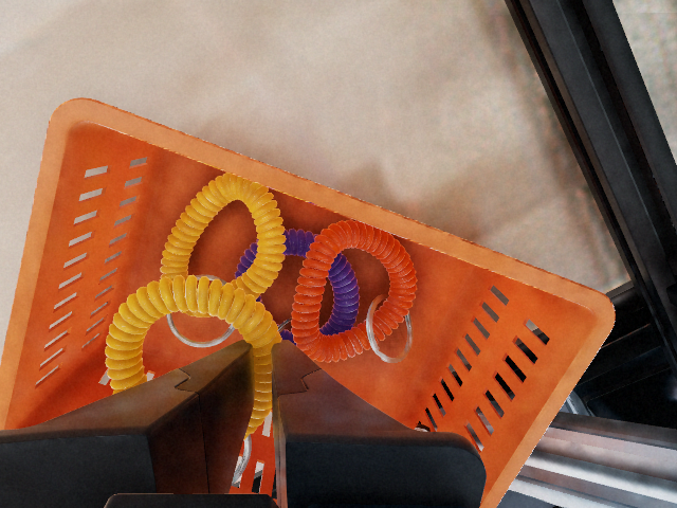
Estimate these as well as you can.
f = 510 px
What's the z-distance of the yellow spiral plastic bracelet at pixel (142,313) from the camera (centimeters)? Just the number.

13

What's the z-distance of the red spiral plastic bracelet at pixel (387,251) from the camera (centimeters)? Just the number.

18

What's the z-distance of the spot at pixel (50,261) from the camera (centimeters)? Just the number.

13

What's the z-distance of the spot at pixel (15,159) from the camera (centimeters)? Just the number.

17

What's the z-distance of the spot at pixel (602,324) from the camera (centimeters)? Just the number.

14

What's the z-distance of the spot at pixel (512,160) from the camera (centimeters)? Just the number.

18

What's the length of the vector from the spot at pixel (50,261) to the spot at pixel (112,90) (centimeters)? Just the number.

7

